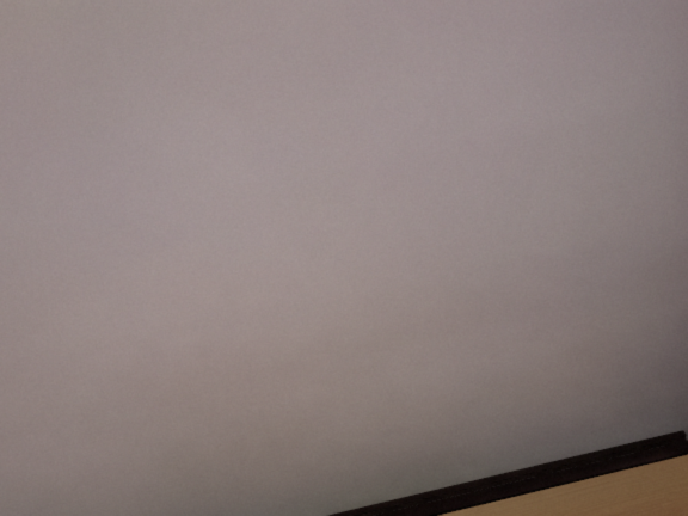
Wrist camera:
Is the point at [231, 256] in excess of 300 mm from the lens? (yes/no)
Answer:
yes
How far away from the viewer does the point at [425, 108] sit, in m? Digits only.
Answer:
0.518
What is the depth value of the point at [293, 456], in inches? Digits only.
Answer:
24.7
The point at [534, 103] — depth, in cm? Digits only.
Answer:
52.6
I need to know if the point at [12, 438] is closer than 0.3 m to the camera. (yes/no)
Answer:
no
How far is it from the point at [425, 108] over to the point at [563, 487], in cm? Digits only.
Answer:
25.6
